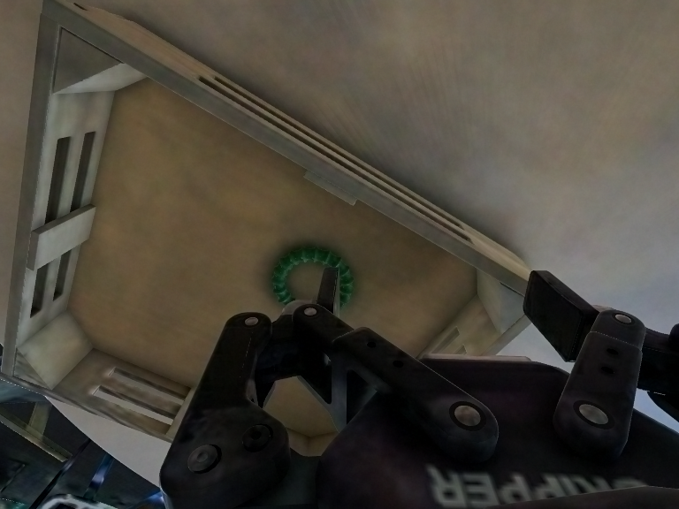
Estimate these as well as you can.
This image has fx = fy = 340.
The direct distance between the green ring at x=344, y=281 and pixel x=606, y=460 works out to 19.5 cm.
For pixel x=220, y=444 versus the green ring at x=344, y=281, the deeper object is the green ring at x=344, y=281.
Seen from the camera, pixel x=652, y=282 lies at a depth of 25.3 cm.
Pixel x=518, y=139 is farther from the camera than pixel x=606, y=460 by 14.7 cm.
